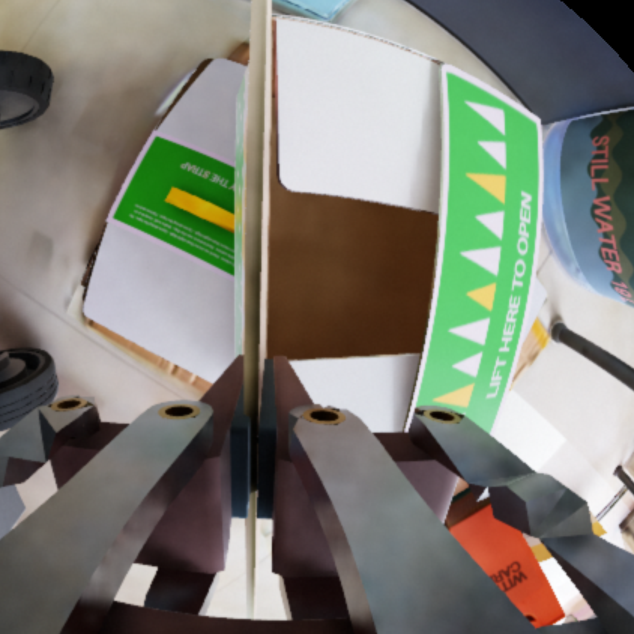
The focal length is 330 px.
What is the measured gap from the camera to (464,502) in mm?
475

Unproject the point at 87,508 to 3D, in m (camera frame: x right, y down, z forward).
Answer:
(-0.017, 0.014, 0.018)

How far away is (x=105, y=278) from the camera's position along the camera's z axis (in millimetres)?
295

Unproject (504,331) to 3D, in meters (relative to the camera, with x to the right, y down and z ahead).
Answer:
(0.138, 0.005, 0.220)

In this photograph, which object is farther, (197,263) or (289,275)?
(197,263)

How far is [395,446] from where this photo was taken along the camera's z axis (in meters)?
0.045

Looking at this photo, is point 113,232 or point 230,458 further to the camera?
point 113,232

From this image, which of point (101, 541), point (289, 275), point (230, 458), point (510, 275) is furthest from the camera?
point (289, 275)

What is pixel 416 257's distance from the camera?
0.308 metres

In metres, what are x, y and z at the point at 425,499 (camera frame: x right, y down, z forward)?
(0.017, 0.026, 0.042)

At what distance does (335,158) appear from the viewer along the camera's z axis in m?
0.165

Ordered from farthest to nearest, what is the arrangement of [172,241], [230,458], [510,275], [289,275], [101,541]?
[172,241] > [289,275] > [510,275] > [230,458] > [101,541]

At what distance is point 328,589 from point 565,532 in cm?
3.6

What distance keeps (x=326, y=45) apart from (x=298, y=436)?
0.622 feet

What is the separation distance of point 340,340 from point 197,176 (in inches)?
8.18

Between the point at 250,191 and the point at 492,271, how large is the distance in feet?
0.655

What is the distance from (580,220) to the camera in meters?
0.304

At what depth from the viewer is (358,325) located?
30.4 cm

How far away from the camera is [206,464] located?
0.037 metres

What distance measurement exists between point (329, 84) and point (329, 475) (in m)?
0.183

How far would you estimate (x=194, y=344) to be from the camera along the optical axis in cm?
32.1

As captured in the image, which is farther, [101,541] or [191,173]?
[191,173]

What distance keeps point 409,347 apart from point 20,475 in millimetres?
334
